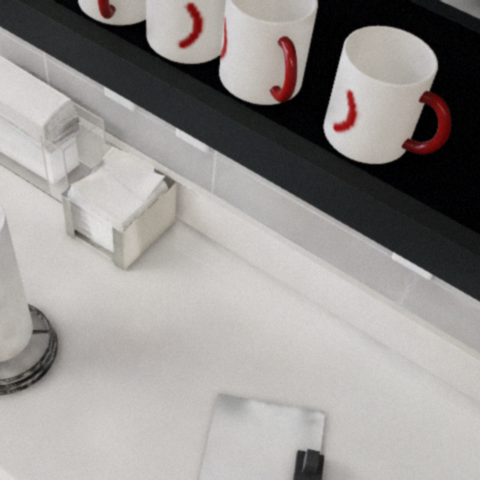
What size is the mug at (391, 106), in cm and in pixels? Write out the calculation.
Real size: about 11.8 cm
Endpoints: (378, 163), (410, 33)
Size in the image = sqrt((410 - 378)^2 + (163 - 33)^2) = 134 px
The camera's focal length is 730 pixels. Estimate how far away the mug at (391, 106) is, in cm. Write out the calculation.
Distance from the camera = focal length * real size / size in the image = 730 * 11.8 / 134 = 64.3 cm
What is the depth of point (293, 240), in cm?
131.1
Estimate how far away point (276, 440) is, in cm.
118.1
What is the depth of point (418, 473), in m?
1.183
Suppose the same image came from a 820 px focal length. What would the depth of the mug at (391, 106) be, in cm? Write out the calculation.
Distance from the camera = focal length * real size / size in the image = 820 * 11.8 / 134 = 72.2 cm
